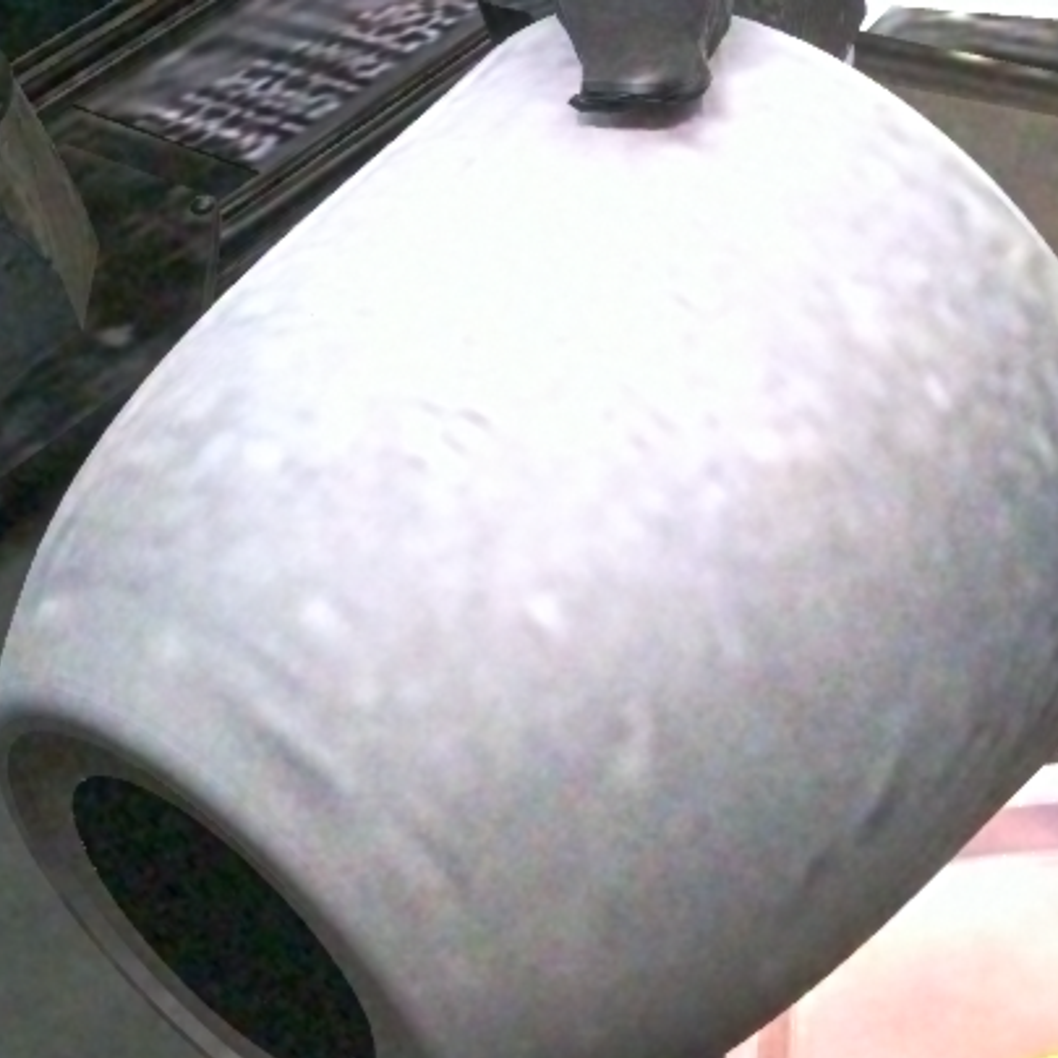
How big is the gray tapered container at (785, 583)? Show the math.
True span ≈ 14.5 cm
Opposite edges: (154, 1010), (989, 175)
Span in the image = √((989 - 154)² + (1010 - 175)²) = 1181 px
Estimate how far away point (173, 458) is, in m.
0.254
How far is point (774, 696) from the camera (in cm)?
24.7
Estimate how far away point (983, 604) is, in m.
0.265
